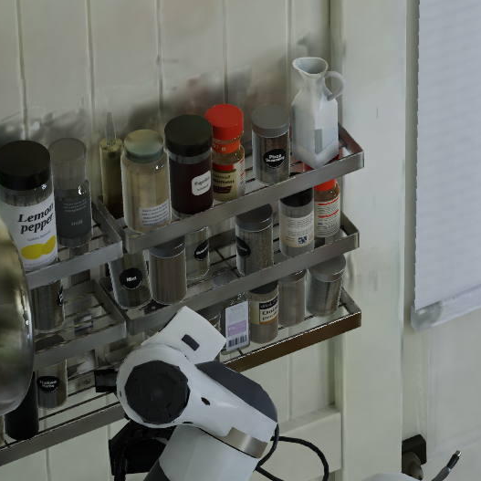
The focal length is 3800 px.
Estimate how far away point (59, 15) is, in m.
4.191
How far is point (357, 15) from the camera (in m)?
4.386
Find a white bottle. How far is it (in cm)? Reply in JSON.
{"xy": [316, 132], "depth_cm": 440.2}
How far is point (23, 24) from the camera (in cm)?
417.1
